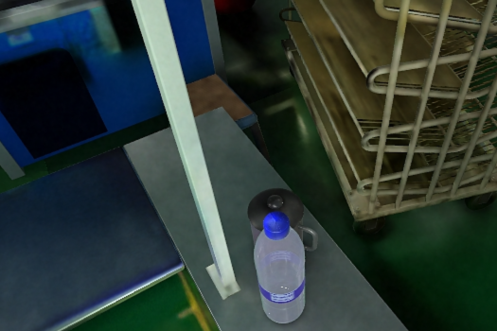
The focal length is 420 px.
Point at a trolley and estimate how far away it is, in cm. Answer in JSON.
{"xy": [370, 73], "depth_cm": 99.9}
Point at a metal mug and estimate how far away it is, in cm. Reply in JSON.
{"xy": [314, 244], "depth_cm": 66.7}
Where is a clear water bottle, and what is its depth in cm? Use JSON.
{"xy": [275, 281], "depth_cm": 53.1}
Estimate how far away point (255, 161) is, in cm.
86.9
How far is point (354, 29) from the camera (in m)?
1.255
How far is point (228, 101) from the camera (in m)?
1.379
